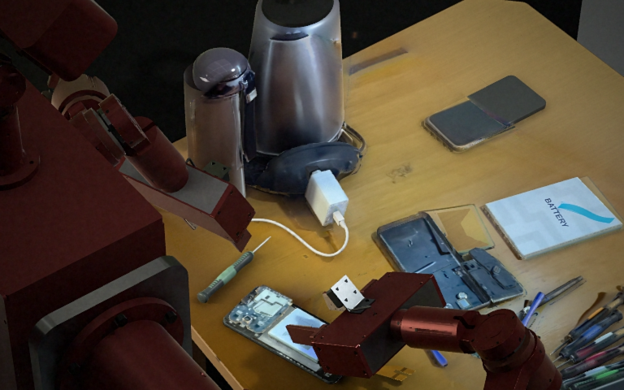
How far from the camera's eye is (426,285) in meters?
2.190

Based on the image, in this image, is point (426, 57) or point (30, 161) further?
point (426, 57)

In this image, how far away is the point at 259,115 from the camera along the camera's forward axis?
2.463 metres

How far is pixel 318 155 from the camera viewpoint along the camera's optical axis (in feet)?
8.082

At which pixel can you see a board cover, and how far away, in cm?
[490,283], 236.5 cm

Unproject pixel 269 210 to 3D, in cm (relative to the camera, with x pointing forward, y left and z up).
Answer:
(246.7, 5.4, -2.0)

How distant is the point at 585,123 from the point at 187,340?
967 millimetres

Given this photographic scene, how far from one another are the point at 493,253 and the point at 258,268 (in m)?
0.290

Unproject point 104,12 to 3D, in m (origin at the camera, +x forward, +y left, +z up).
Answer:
(1.671, 0.177, 0.155)

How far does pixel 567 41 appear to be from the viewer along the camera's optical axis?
2.713 meters

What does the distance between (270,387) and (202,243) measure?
249mm

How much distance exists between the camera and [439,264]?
7.875 ft

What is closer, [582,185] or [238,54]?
[238,54]

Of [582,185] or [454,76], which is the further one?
[454,76]

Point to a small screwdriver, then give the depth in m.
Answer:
[613, 337], 2.304 m

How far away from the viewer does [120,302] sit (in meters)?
1.686

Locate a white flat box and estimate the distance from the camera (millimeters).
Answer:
(555, 227), 2440 millimeters

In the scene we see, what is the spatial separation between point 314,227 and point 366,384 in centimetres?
26.2

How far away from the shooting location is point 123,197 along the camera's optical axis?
1.737 meters

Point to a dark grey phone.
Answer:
[513, 107]

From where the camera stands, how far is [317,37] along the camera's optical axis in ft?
7.850
